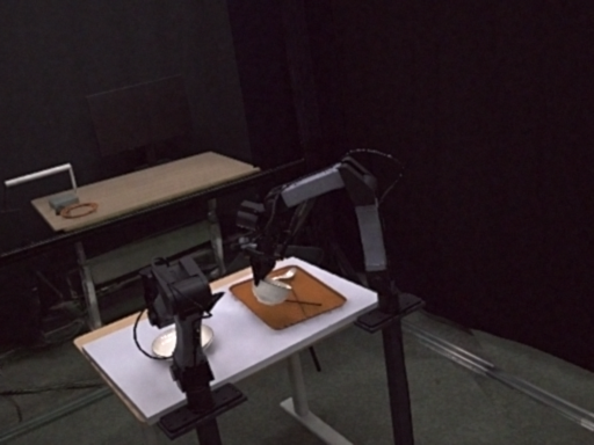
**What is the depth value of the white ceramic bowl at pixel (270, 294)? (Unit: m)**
1.90 m

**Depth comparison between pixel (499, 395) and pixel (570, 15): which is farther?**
pixel (499, 395)

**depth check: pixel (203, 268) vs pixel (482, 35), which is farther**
pixel (482, 35)

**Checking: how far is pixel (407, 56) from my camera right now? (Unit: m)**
2.75 m

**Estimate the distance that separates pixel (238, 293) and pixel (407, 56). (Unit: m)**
1.26 m

